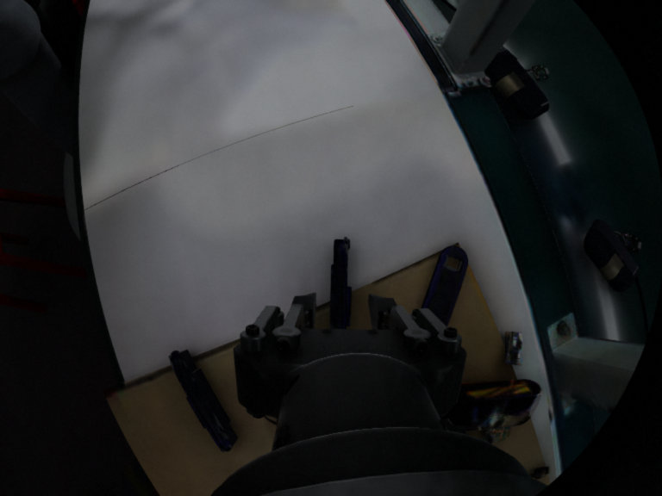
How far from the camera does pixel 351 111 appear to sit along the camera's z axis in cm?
28.9

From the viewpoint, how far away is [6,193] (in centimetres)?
69.8

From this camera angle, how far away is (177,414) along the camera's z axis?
0.25 m

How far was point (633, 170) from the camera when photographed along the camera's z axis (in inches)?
12.71

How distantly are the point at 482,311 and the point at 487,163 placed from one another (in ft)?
0.46

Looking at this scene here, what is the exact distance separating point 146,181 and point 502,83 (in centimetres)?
39.3

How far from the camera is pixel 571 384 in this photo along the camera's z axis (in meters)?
0.23

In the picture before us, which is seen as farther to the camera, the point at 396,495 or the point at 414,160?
the point at 414,160

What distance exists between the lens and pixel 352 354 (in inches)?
3.73

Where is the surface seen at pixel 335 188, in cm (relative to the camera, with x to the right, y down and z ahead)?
(0.4, -5.1, 27.9)

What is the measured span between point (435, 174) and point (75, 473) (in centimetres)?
172.3

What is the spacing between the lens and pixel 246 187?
0.28 m

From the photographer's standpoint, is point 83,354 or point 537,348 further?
point 83,354

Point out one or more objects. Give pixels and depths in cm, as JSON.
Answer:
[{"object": "dark navy cover", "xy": [343, 299], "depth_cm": 24.0}, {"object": "dark cover plate", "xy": [444, 281], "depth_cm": 26.1}]

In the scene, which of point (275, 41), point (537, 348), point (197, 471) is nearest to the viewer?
point (197, 471)

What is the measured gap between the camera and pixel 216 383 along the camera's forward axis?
25.3 centimetres

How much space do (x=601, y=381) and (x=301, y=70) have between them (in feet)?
1.29

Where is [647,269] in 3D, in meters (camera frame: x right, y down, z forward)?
(0.433, 0.029, 0.305)
